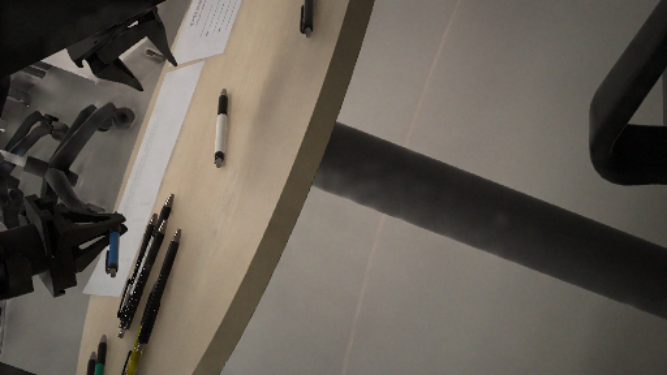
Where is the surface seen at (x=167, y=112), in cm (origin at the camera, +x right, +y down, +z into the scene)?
(-20.5, -9.3, 307.1)

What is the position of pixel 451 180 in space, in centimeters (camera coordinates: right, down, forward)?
(13.5, -0.8, 283.6)

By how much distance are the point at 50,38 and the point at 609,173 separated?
1.605 ft

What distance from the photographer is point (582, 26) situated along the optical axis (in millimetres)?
4048

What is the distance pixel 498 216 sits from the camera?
284.6cm

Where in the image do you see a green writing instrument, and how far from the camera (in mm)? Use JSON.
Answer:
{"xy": [102, 361], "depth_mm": 2881}

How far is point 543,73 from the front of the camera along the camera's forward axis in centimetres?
414.9

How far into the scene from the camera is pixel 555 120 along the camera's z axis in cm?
401.2

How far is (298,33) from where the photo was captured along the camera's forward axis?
255.3 cm

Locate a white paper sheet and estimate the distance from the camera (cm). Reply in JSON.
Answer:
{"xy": [138, 207], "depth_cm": 302.7}

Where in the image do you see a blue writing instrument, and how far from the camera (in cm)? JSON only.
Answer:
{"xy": [115, 244], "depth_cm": 272.3}

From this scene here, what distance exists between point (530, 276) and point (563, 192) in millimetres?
141

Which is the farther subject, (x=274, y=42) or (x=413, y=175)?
(x=413, y=175)

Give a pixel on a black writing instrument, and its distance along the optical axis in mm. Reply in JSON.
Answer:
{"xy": [153, 304], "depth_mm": 2714}

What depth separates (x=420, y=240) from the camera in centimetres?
446.7

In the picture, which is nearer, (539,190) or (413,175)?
(413,175)

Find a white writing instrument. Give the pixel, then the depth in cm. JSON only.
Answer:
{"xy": [220, 154], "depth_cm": 267.1}

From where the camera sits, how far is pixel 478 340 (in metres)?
3.984

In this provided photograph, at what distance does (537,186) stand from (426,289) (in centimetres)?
42.5

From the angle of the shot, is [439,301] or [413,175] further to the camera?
[439,301]

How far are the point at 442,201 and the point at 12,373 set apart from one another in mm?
824

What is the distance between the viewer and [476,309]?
13.286ft
